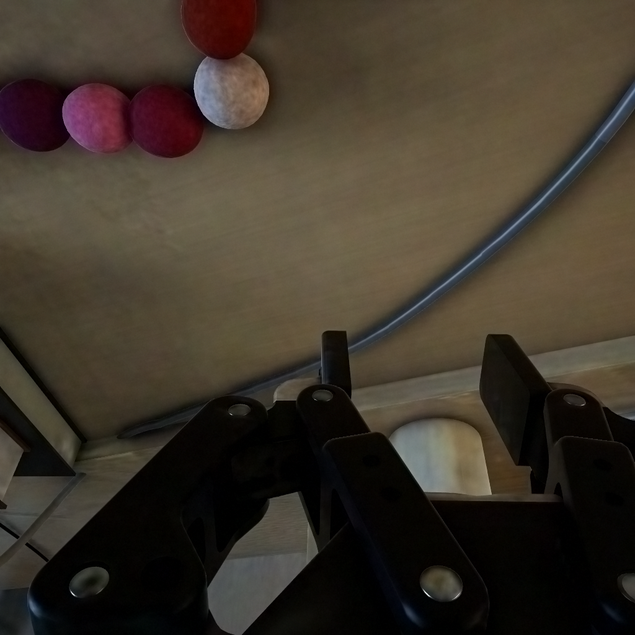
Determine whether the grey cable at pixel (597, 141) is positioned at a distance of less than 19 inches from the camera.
Yes.
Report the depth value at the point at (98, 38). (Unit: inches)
It's 8.1 inches away.
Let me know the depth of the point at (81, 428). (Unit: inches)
Its depth is about 16.5 inches.
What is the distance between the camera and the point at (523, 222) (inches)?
It's about 10.0 inches away.
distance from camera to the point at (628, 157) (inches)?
Close to 9.2 inches.
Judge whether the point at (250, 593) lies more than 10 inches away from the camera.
Yes.
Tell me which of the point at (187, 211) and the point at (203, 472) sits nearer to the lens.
The point at (203, 472) is nearer the lens.
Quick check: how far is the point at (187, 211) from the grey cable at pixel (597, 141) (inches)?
Estimated: 7.1 inches.
